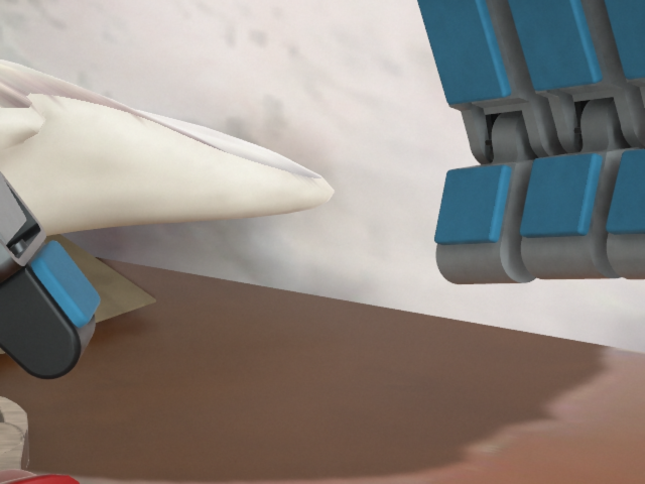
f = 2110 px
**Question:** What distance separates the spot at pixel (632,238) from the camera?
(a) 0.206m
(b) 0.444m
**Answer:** (b)

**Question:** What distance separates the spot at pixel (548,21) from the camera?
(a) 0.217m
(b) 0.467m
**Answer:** (b)

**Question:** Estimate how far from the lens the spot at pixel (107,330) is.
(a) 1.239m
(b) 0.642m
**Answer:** (b)

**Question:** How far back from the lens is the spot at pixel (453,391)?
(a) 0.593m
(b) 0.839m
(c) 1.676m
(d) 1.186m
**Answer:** (a)

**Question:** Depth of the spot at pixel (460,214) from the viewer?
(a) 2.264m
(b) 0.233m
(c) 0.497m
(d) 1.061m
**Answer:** (c)

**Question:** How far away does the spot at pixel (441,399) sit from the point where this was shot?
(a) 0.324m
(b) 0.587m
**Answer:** (b)

